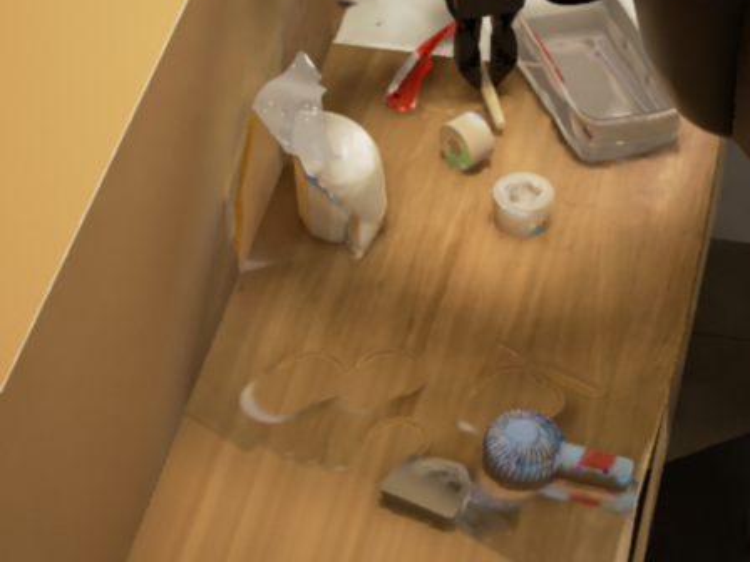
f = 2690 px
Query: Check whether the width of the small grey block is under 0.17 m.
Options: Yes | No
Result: Yes
